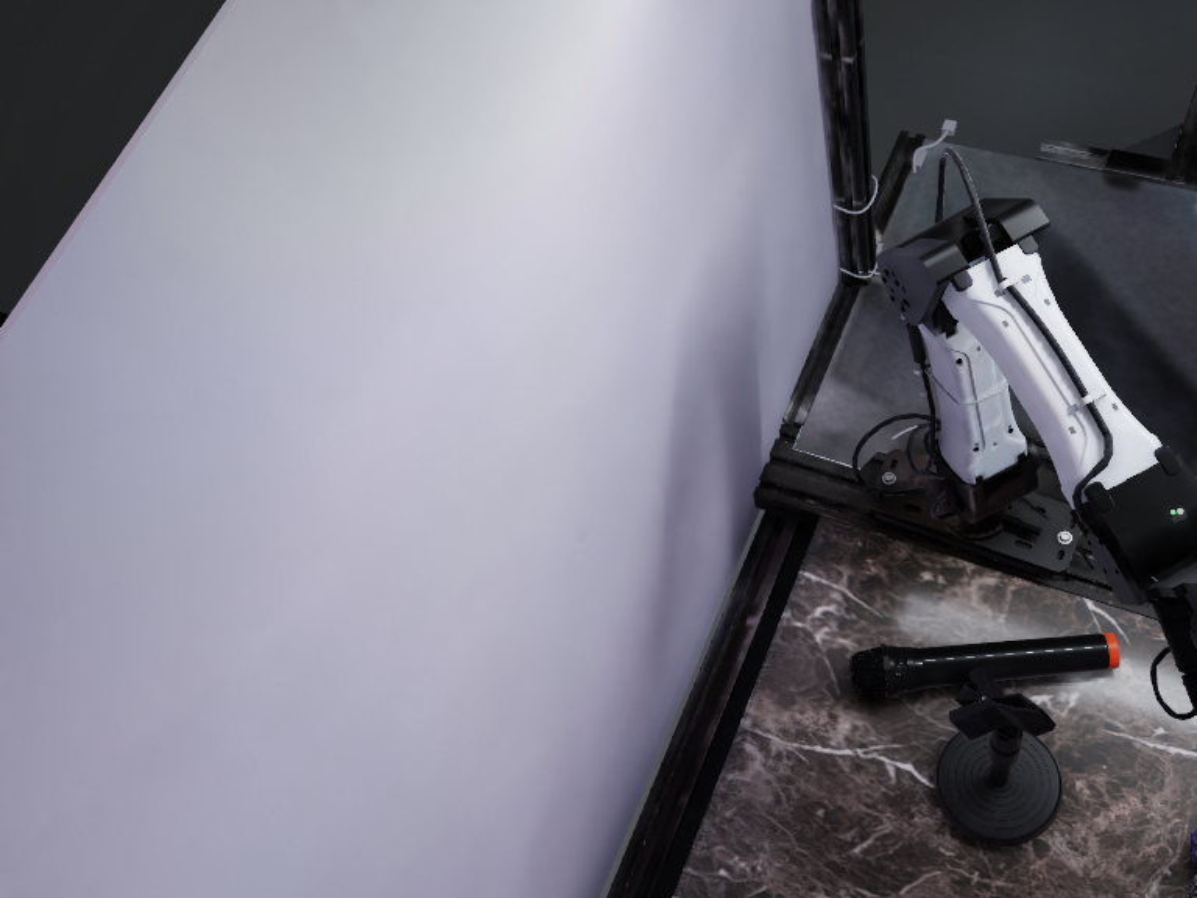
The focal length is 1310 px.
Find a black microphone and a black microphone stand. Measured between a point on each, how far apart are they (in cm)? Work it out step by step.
Black microphone: pixel (1046, 657), depth ~ 120.0 cm
Black microphone stand: pixel (999, 808), depth ~ 116.4 cm
Difference across the image ~ 14.0 cm
Depth difference = 120.0 - 116.4 = 3.6 cm
Distance = sqrt(difference across the image**2 + depth difference**2) = sqrt(14.0**2 + 3.6**2) = 14.5 cm
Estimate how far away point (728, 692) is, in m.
1.327
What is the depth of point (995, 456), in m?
1.129
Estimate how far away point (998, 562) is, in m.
1.288
